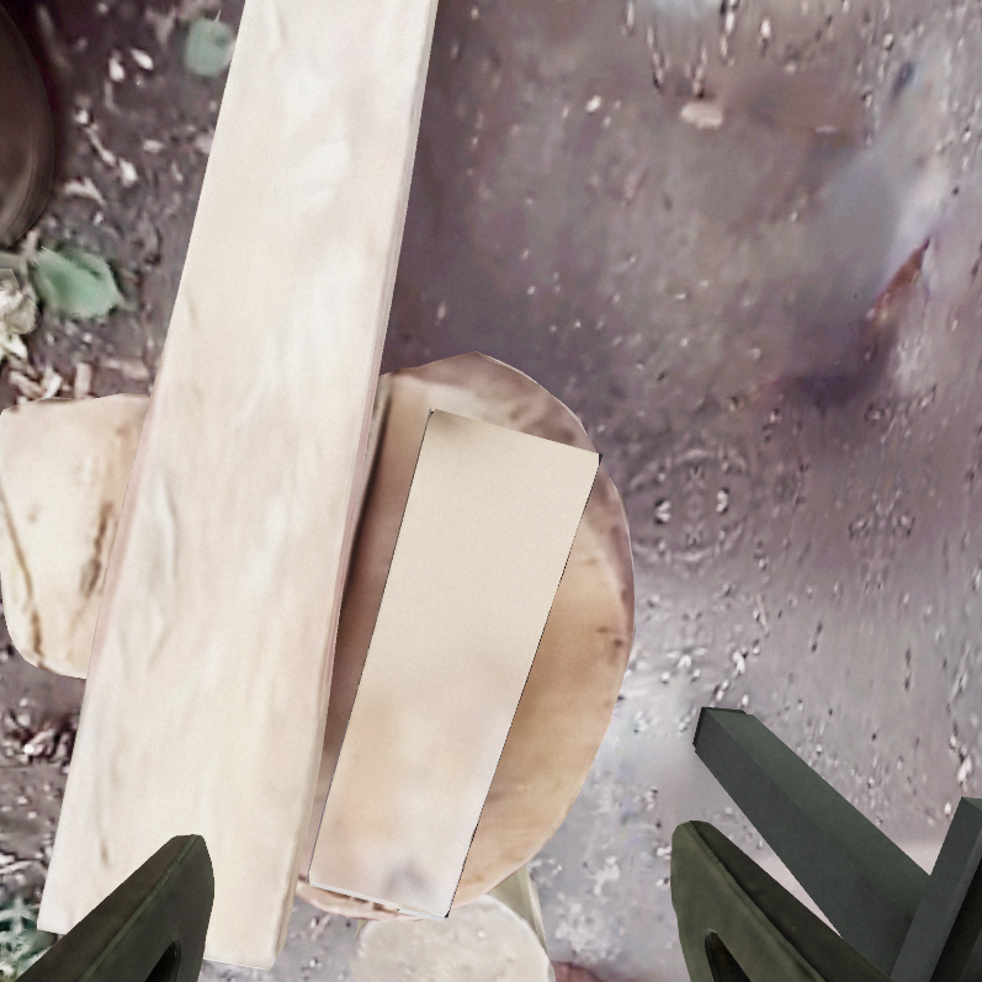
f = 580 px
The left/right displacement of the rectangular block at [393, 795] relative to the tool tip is 1.3 centimetres left.
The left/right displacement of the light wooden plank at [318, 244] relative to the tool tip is 3.9 centimetres left.
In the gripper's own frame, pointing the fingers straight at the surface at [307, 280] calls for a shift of 4.3 centimetres left and 8.5 centimetres up.
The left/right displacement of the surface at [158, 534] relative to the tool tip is 8.8 centimetres left.
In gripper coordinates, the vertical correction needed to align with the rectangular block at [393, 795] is 7.2 centimetres down.
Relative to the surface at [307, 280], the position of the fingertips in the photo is lower.
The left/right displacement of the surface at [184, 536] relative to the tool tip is 7.9 centimetres left.
